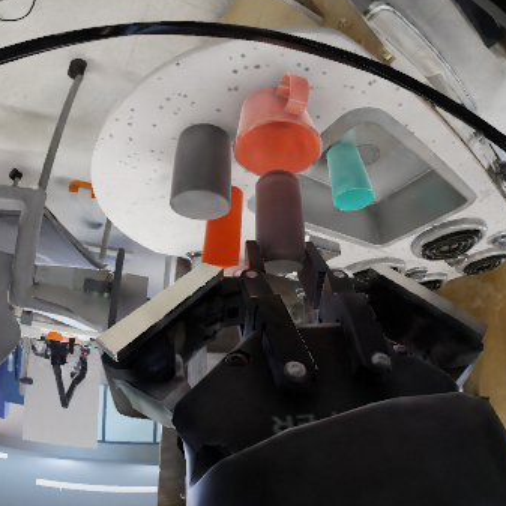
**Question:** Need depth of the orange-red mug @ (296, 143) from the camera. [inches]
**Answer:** 8.2 in

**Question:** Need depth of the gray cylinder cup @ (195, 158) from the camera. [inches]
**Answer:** 8.1 in

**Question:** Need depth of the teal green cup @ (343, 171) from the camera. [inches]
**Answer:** 11.8 in

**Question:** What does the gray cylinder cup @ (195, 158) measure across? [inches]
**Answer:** 1.6 in

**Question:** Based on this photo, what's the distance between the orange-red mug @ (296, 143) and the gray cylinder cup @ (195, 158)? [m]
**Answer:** 0.074 m

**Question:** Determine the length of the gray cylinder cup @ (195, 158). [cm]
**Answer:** 7.3 cm

